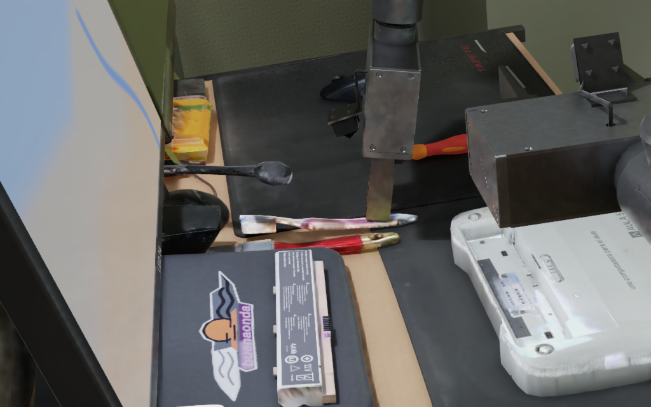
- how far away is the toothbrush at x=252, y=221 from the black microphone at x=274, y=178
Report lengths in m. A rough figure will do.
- 0.12 metres.
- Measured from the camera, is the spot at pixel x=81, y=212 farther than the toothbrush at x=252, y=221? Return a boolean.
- False
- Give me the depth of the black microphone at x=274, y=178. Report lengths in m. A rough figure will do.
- 1.00 metres.
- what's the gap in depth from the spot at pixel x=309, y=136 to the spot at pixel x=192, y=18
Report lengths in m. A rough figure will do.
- 1.61 metres.
